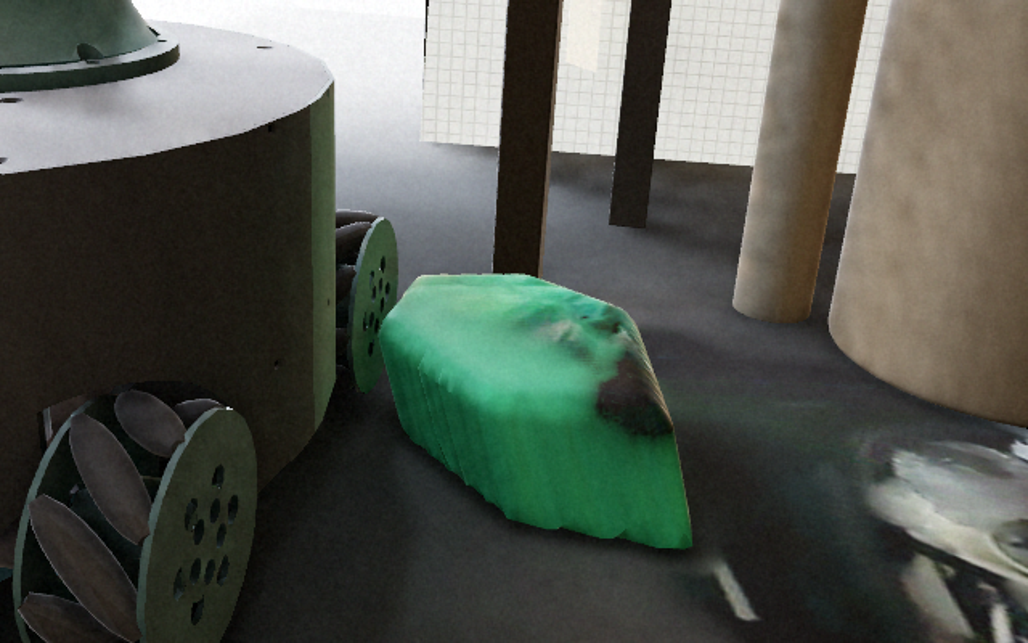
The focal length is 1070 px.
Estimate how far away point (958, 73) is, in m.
0.812
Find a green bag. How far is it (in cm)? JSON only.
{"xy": [500, 354], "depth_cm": 72.0}
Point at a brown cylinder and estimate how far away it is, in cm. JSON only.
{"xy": [803, 155], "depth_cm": 96.6}
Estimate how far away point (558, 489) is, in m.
0.675
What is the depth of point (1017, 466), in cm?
80.2
